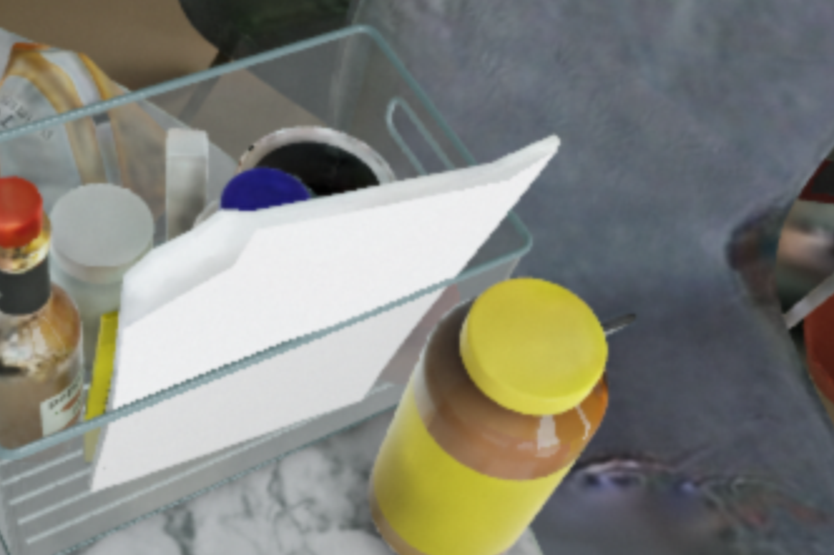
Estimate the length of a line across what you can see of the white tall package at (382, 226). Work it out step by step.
True size: about 16.9 cm
Endpoints: (118, 328), (544, 165)
Size in pixels = sqrt((544 - 118)^2 + (328 - 165)^2) = 456 px
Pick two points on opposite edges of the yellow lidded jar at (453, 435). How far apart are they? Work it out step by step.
True size: about 7.3 cm
Endpoints: (399, 406), (552, 489)
Size in pixels = sqrt((552 - 399)^2 + (489 - 406)^2) = 174 px
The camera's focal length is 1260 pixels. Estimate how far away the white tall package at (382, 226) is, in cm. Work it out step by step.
Depth = focal length * true size / size in pixels = 1260 * 16.9 / 456 = 46.7 cm
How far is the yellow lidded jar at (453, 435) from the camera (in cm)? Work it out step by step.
Depth = focal length * true size / size in pixels = 1260 * 7.3 / 174 = 52.9 cm
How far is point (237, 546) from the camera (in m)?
0.59
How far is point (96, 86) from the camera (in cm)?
63.8
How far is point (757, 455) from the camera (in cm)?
98.2
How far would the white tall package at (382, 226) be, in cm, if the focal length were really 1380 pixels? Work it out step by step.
Depth = focal length * true size / size in pixels = 1380 * 16.9 / 456 = 51.1 cm
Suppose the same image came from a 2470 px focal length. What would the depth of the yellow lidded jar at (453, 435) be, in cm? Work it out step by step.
Depth = focal length * true size / size in pixels = 2470 * 7.3 / 174 = 103.6 cm
